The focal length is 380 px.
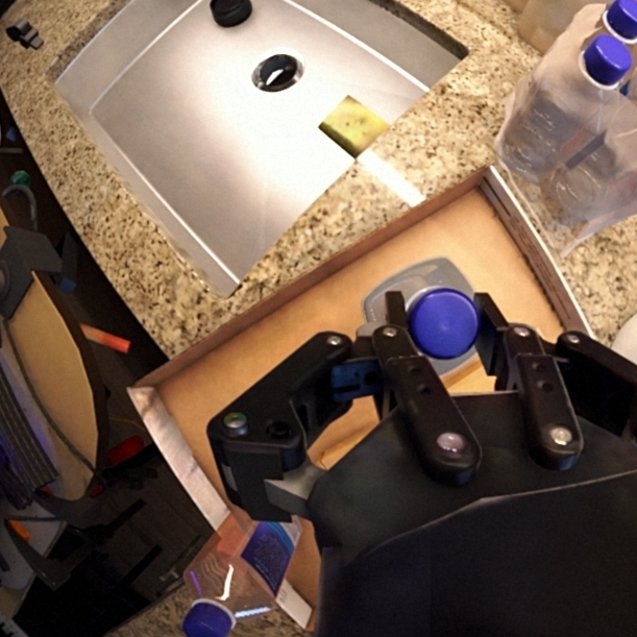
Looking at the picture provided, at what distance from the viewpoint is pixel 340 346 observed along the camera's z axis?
119 mm

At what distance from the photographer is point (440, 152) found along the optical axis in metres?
0.33

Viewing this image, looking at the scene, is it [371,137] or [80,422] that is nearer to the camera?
[80,422]

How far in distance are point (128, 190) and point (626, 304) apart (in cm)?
56.2

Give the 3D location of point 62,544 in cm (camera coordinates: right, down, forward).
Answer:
(-93.2, 82.9, 100.8)

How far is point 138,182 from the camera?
499 millimetres

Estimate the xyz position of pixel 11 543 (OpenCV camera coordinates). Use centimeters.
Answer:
(-44.8, 33.6, 36.6)

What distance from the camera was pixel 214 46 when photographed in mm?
515

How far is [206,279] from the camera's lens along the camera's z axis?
387mm

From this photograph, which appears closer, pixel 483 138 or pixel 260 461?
pixel 260 461

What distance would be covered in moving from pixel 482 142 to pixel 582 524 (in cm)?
37.6

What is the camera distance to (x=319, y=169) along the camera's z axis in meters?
0.49

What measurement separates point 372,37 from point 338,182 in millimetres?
293

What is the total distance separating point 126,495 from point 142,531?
0.17 metres

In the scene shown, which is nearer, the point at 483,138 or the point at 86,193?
the point at 483,138

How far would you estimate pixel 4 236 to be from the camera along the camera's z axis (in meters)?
0.36

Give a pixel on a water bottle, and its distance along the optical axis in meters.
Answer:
[261,552], 0.267 meters

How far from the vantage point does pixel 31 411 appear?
341 millimetres
